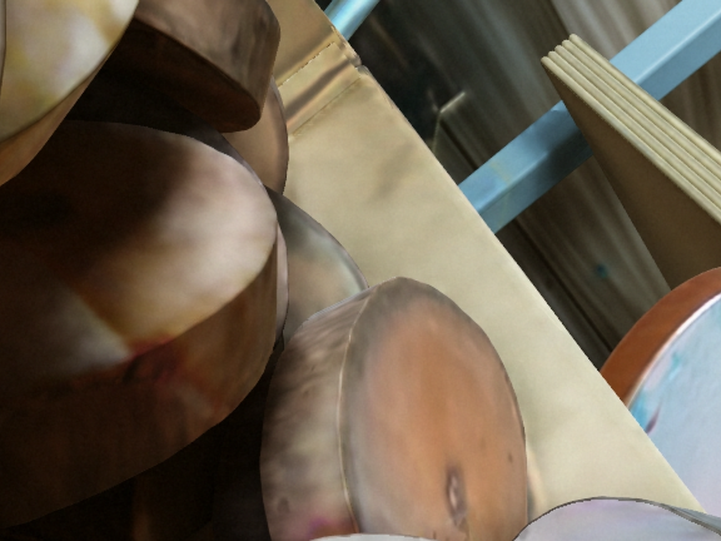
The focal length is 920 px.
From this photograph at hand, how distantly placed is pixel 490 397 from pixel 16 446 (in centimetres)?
10.1

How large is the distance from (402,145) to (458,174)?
1.175 ft

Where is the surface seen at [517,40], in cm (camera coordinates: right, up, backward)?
(9.7, 14.1, -56.0)

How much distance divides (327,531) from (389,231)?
0.12 metres

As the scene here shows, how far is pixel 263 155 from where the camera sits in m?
0.23

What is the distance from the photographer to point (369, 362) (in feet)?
0.45

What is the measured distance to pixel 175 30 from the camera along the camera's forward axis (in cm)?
13.5

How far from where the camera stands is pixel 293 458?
5.18 inches

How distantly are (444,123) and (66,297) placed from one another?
19.47 inches

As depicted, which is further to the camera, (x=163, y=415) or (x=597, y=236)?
(x=597, y=236)

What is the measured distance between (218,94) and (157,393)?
73 millimetres

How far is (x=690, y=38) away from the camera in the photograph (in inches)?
19.17

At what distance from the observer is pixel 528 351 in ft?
0.66

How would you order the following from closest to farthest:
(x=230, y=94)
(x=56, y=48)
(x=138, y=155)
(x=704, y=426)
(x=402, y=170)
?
(x=56, y=48)
(x=138, y=155)
(x=230, y=94)
(x=402, y=170)
(x=704, y=426)

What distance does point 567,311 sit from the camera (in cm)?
74.2

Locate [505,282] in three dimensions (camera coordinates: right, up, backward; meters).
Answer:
(0.034, -0.003, -0.213)

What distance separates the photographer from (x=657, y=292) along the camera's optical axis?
771mm

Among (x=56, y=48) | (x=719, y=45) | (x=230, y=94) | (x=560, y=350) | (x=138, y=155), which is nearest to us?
(x=56, y=48)

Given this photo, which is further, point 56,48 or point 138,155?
point 138,155

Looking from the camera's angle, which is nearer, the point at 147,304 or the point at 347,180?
the point at 147,304

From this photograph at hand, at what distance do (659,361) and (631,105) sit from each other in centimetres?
16.5

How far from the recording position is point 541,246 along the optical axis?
0.68 meters

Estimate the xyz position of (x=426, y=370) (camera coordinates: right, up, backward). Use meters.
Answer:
(0.011, -0.017, -0.154)
